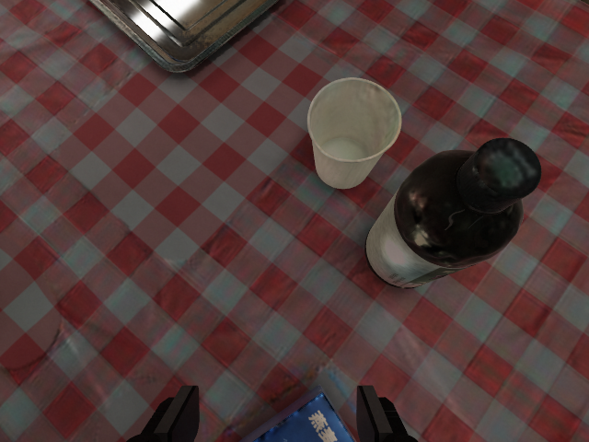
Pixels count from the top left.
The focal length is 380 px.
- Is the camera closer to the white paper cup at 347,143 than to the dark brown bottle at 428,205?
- no
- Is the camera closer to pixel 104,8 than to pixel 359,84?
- no
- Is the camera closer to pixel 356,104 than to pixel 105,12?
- yes
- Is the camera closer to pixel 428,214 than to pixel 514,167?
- no
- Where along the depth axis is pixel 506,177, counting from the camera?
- 0.160 m.
